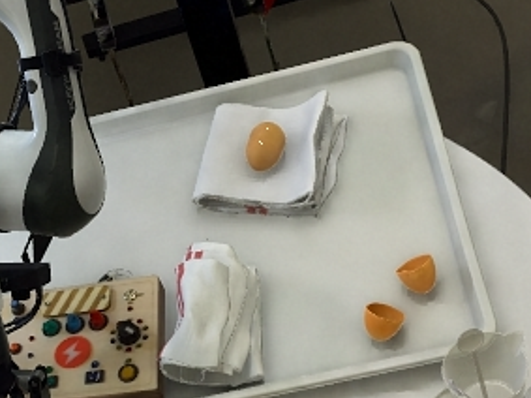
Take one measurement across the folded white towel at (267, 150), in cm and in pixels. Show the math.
Real size ≈ 16.1 cm
Edges: (206, 146), (339, 156)
Apparent size = √((339 − 206)² + (156 − 146)²) = 133 px
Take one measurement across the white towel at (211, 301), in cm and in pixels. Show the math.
Real size ≈ 16.0 cm
Edges: (211, 242), (211, 384)
Apparent size = 384 − 242 = 142 px
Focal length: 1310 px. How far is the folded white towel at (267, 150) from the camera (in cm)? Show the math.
Depth = focal length × real size ÷ apparent size = 1310 × 16.1 ÷ 133 = 158.6 cm
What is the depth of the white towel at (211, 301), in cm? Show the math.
Depth = focal length × real size ÷ apparent size = 1310 × 16.0 ÷ 142 = 147.6 cm
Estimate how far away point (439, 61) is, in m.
2.578
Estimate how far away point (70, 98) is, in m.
1.203
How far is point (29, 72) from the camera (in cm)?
119.0
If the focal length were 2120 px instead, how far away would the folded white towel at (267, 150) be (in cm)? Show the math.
Depth = focal length × real size ÷ apparent size = 2120 × 16.1 ÷ 133 = 256.6 cm
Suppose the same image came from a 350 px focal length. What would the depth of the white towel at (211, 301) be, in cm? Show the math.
Depth = focal length × real size ÷ apparent size = 350 × 16.0 ÷ 142 = 39.4 cm
